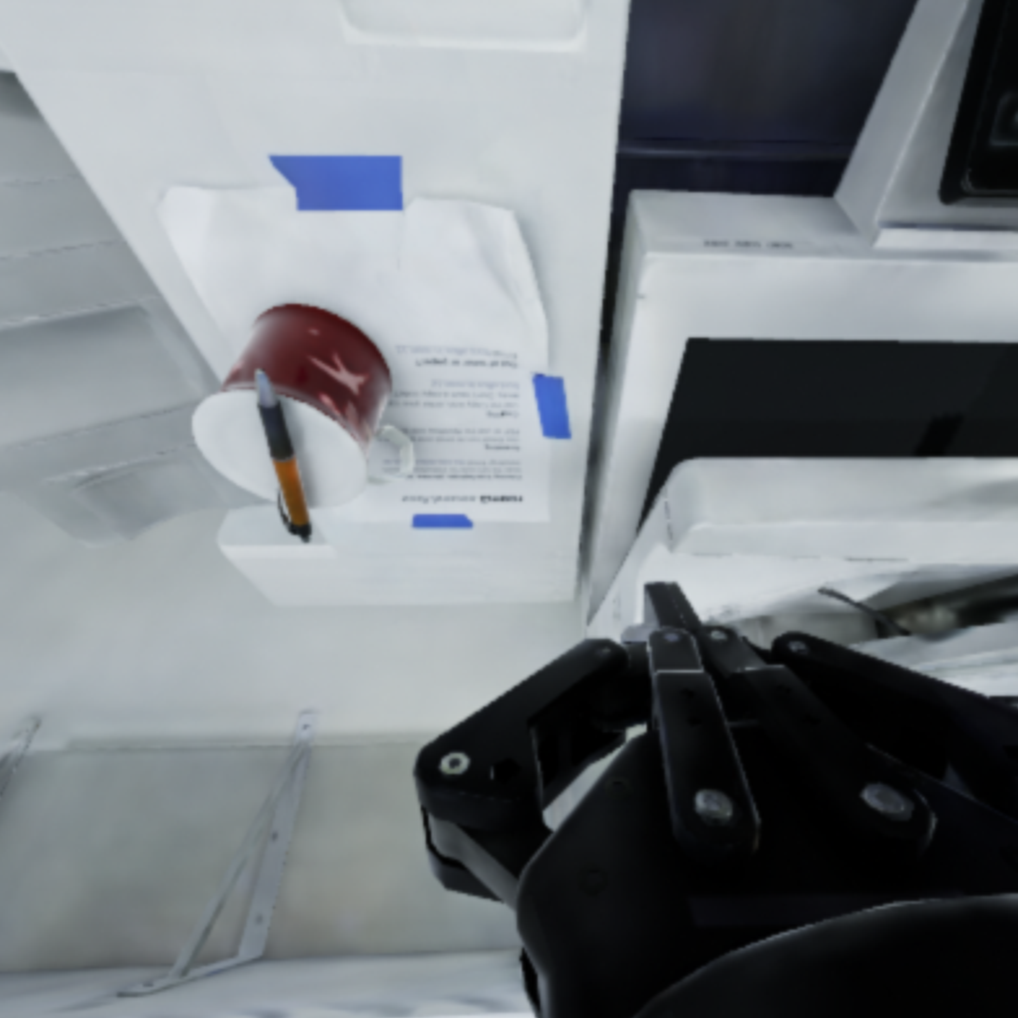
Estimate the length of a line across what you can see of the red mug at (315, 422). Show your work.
Physical size ≈ 12.6 cm
Opposite edges: (267, 498), (371, 335)
Size in pixels = √((371 − 267)² + (498 − 335)²) = 193 px
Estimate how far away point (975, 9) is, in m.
0.218
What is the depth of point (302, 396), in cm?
25.3
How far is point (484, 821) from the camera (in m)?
0.079
